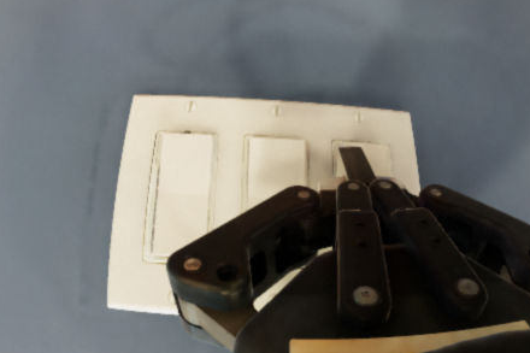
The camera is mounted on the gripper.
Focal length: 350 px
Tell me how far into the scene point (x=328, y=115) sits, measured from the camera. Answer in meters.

0.190 m

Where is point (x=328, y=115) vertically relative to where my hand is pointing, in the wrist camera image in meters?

up by 0.017 m

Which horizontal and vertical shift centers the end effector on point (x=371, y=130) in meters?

right by 0.017 m / up by 0.009 m

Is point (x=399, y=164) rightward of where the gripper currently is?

yes

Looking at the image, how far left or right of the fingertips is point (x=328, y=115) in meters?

left by 0.007 m

